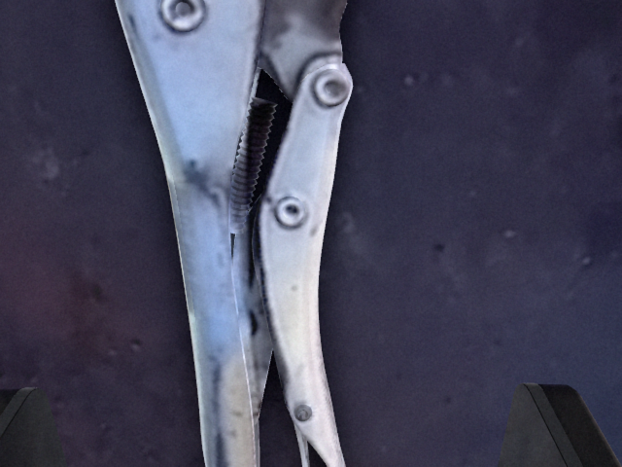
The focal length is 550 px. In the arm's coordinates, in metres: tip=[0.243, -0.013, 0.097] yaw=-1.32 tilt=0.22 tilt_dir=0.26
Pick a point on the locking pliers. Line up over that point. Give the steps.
Locking pliers: at (230, 288)
Spot straight below the gripper: (295, 276)
Offset right in the image ≈ -0.016 m
Offset up in the image ≈ -0.003 m
Image right, in the arm's axes = (cos(yaw), sin(yaw)) = (cos(-1.32), sin(-1.32)) = (0.248, -0.969)
Image up, in the arm's axes = (-sin(yaw), cos(yaw)) = (0.969, 0.248)
Move = offset right · image right + offset up · image up = -0.016 · (0.248, -0.969) + (-0.003) · (0.969, 0.248) = (-0.007, 0.015) m
Target = tip + move = (0.243, -0.013) + (-0.007, 0.015) = (0.236, 0.002) m
Distance to move = √((-0.007)² + 0.015²) = 0.017 m
Lined up already (within 0.02 m)? 0.017 < 0.02, so yes
